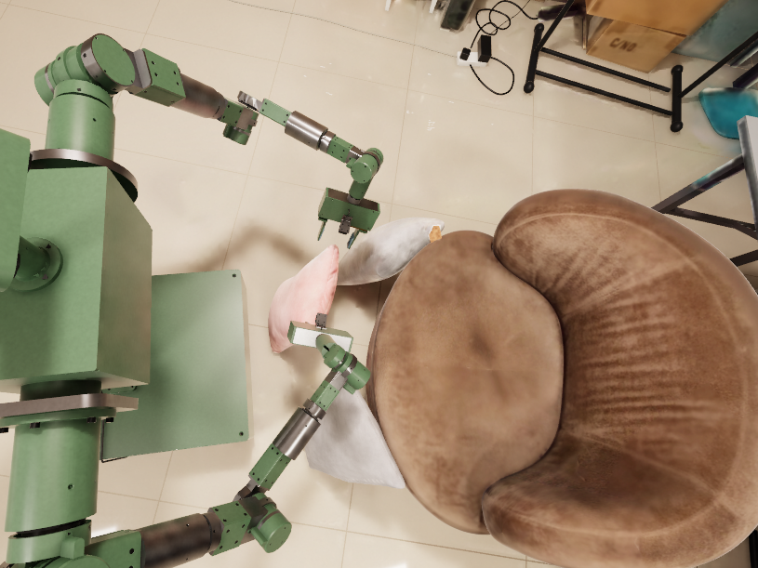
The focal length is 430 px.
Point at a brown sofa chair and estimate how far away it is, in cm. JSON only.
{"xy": [612, 411], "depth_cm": 104.3}
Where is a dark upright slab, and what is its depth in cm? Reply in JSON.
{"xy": [457, 22], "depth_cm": 205.1}
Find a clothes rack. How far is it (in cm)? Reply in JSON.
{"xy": [539, 29], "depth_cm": 212.7}
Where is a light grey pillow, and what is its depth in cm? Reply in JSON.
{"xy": [379, 253], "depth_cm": 131.6}
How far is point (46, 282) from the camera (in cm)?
51.5
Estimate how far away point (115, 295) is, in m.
0.573
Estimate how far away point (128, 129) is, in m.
1.757
